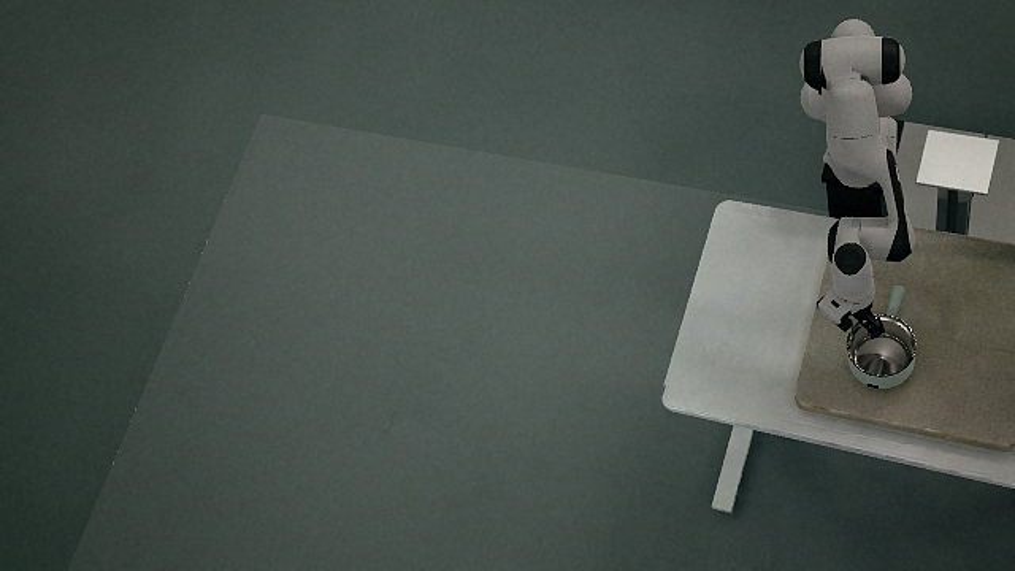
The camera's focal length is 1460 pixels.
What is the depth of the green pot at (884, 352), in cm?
339.9
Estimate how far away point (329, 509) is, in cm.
461.0
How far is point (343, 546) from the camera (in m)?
4.547
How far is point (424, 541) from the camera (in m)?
4.491
